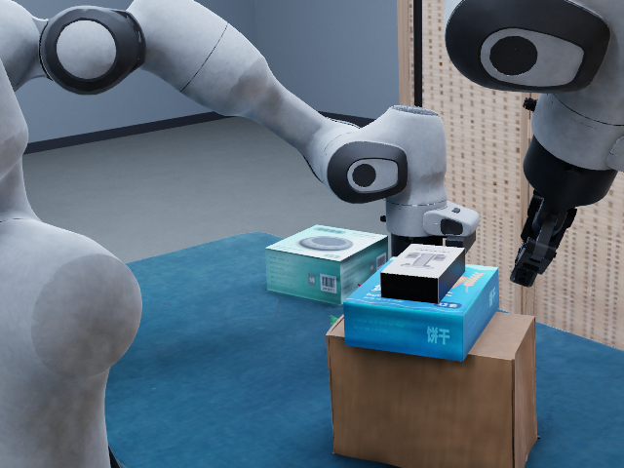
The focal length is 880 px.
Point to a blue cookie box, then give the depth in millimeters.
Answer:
(470, 298), 980 millimeters

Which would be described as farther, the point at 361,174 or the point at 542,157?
the point at 361,174

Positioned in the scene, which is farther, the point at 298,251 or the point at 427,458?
the point at 298,251

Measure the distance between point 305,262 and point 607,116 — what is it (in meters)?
0.952

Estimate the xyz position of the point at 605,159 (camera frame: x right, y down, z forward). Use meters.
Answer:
(0.227, -0.058, 0.683)

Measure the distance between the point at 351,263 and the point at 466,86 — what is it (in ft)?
2.915

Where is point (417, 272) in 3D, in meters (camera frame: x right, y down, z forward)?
(0.117, 0.043, 0.981)

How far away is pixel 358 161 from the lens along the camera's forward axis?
1.186 meters

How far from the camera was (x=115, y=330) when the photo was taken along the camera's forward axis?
635mm

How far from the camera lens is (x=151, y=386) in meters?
1.283

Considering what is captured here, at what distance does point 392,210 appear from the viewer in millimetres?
1252

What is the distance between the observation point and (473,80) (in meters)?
0.649

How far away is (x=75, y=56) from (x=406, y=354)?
0.510 m

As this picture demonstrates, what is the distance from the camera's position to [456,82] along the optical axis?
2.293 m

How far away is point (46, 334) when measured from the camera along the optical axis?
610mm

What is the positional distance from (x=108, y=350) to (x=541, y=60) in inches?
14.49

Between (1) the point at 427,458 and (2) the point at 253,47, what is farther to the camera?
(2) the point at 253,47

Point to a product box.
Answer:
(438,272)

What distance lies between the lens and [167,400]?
4.067 ft
